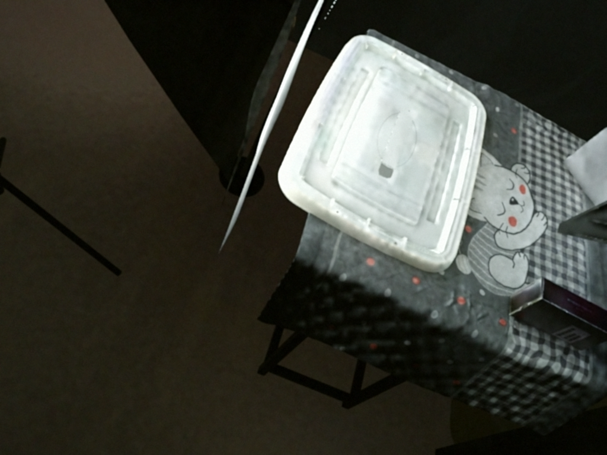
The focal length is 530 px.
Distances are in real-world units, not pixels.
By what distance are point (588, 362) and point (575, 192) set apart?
1.022 feet

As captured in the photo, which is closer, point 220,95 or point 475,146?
point 220,95

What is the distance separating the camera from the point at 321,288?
2.270ft

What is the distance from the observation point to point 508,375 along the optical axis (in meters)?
0.744

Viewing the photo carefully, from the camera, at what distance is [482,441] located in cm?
124.4

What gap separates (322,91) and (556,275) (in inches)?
17.67

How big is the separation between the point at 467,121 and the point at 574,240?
0.258 metres

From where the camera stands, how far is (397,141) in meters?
0.806

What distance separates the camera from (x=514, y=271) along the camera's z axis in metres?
0.778

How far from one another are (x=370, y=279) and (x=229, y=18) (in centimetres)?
43.6

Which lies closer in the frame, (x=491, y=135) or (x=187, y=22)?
(x=187, y=22)

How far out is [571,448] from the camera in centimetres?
99.2

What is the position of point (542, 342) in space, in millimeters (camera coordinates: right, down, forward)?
(327, 157, 729)

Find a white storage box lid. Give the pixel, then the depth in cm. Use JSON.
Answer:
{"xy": [403, 196], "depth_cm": 75.6}

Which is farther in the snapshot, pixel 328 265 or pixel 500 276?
pixel 500 276

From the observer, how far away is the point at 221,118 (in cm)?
73.2

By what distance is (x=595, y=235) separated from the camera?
649 mm

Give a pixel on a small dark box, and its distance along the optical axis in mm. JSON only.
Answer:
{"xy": [551, 305], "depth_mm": 689}

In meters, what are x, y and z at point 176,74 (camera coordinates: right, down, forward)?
(-0.161, -0.194, 0.674)
